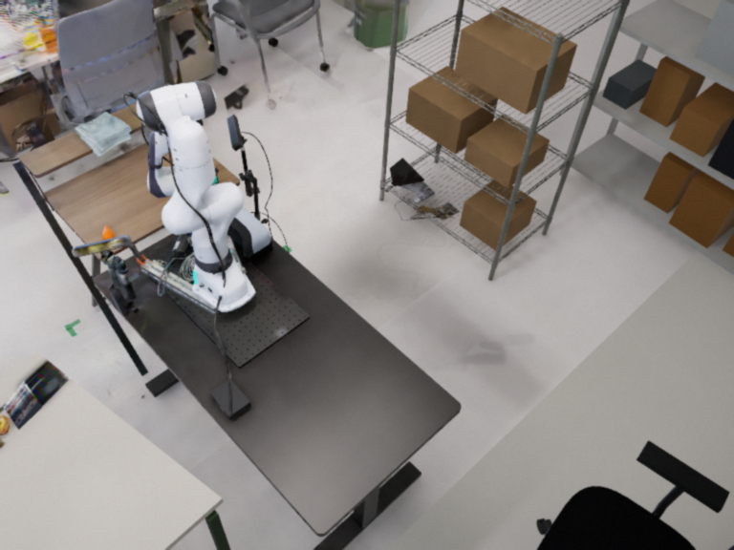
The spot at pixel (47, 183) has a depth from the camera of 3.7 m.
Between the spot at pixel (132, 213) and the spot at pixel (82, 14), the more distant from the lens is the spot at pixel (82, 14).
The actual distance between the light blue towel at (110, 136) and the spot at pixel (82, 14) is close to 0.7 m.
